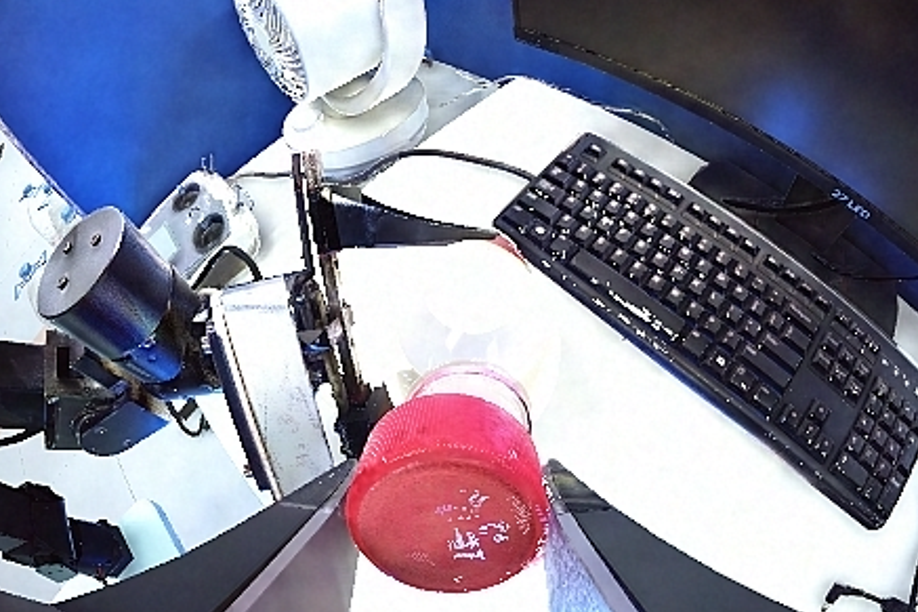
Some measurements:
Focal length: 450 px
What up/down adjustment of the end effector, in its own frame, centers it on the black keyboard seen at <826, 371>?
0.061 m down
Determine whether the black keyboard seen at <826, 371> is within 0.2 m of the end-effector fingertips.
nope
